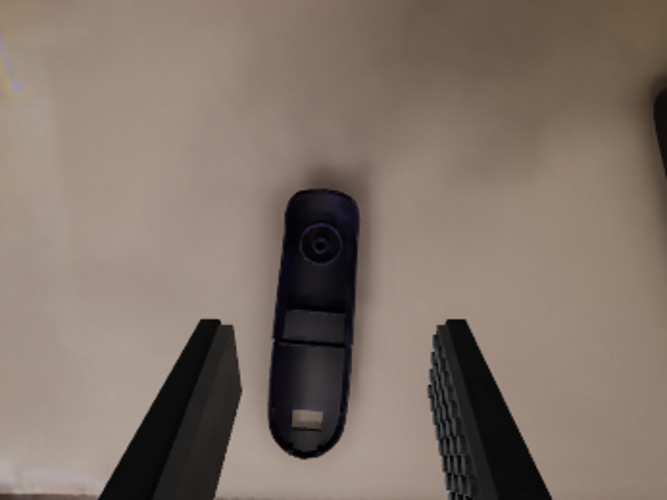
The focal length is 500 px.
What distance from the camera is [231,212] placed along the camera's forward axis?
177 mm

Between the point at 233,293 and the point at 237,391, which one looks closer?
the point at 237,391

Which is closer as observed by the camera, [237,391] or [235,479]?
[237,391]

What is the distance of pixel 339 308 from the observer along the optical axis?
0.179 m

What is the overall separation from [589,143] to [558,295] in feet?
0.178

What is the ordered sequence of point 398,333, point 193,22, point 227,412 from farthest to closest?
point 398,333, point 193,22, point 227,412

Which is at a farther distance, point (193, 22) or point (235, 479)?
point (235, 479)

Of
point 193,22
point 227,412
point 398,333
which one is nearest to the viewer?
point 227,412

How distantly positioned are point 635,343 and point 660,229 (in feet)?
0.142

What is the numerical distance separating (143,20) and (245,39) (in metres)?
0.032

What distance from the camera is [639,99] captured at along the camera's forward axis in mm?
166

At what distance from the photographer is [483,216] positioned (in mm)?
176

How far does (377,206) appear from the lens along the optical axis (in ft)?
0.575

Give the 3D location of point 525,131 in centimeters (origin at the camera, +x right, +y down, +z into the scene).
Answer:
(6.5, -4.0, 16.9)

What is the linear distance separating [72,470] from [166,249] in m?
0.100

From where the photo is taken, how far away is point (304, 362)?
0.185 metres

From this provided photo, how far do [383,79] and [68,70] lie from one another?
0.102m

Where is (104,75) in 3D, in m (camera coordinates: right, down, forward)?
(-0.074, -0.056, 0.167)

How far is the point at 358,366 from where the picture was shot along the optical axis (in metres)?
0.189

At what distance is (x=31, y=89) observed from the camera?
16.9 cm

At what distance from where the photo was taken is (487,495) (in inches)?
2.83

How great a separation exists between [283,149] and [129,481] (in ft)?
0.392

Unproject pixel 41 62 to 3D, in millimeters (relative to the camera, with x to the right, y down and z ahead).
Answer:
(-94, -60, 167)
